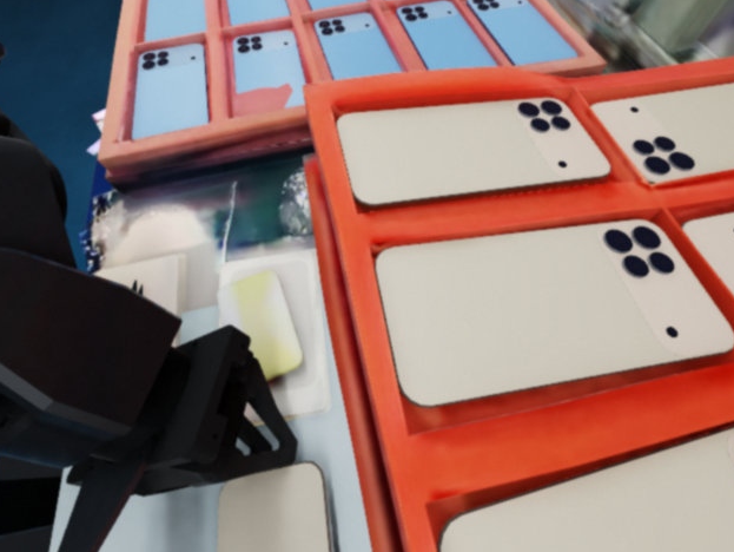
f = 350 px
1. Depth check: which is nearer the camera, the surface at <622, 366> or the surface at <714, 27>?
surface at <622, 366>
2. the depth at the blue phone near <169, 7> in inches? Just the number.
18.7
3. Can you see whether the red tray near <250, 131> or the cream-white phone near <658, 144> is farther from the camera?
red tray
